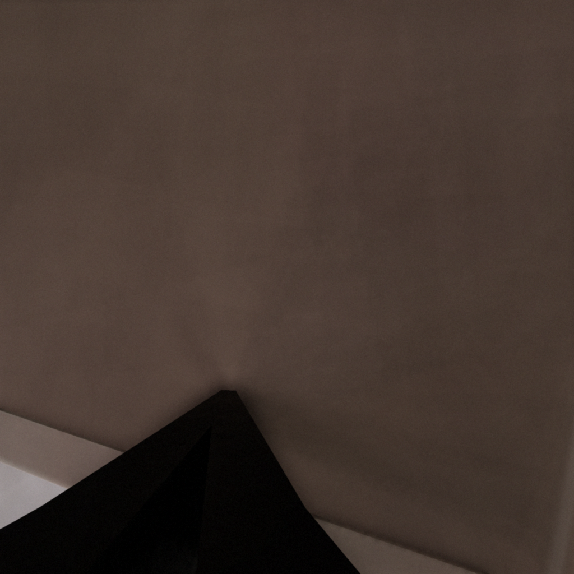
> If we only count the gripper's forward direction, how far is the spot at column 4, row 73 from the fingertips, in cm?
3.8cm
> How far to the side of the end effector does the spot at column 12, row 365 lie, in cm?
5.6cm to the left
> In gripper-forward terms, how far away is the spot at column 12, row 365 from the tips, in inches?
0.8in
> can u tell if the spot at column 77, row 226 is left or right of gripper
left
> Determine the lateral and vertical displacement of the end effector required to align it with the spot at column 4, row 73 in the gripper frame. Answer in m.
0.058m to the left and 0.072m up
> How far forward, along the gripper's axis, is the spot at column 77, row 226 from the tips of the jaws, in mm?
23mm
